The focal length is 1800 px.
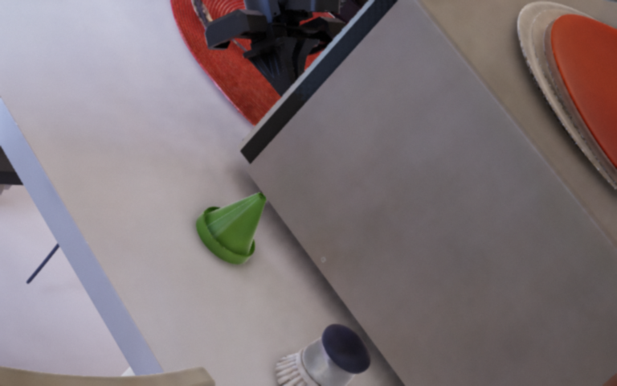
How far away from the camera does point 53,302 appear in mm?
2835

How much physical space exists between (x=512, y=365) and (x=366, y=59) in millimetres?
344

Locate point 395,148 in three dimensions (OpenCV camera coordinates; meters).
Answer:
(0.089, -0.045, 1.840)

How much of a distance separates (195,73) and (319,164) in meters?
0.248

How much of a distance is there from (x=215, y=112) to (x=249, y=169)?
0.120m

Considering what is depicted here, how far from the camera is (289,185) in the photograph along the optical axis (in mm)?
1917

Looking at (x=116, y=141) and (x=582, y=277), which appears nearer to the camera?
(x=582, y=277)

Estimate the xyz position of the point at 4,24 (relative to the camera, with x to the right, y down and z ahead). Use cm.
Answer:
(-31.7, -17.5, 188.1)

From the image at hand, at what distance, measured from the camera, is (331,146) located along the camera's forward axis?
1.884 m

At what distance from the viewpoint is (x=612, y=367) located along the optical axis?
172.7 cm

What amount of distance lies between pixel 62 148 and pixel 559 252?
0.502 m

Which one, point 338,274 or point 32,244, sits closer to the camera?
point 338,274

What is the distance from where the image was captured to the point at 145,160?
1880 millimetres

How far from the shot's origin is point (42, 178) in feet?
5.755

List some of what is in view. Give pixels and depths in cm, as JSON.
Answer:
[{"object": "dish brush", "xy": [347, 359], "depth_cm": 173.4}, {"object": "green funnel", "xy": [216, 232], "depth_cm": 184.2}]

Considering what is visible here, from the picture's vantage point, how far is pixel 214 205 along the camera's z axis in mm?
1907

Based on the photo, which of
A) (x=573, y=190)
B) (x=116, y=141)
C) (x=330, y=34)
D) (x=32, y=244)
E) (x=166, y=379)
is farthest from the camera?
(x=32, y=244)

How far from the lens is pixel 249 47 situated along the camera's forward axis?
218.8 centimetres
